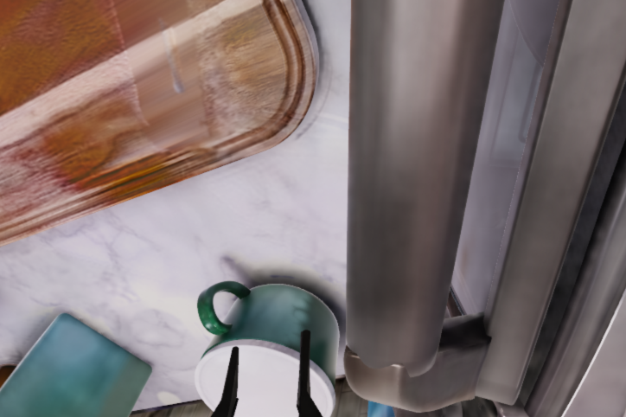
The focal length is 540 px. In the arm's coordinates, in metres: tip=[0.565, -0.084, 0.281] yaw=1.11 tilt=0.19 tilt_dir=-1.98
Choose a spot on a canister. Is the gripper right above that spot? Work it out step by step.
Canister: at (53, 400)
Where the gripper would land: (366, 54)
Gap right in the picture ≈ -0.252 m
Gap up in the picture ≈ -0.288 m
Picture right, in the arm's axes = (cos(yaw), sin(yaw)) = (cos(1.11), sin(1.11)) = (0.445, 0.896)
Picture up, in the arm's axes = (-sin(yaw), cos(yaw)) = (-0.896, 0.445)
Move = gap right × picture right + gap up × picture up = -0.252 × (0.445, 0.896) + (-0.288) × (-0.896, 0.445) = (0.146, -0.354) m
Goal = tip + move = (0.565, -0.084) + (0.146, -0.354) = (0.711, -0.438) m
Length of the move = √(0.146² + (-0.354)²) = 0.383 m
Lined up (within 0.02 m)? 0.383 ≥ 0.02, so no
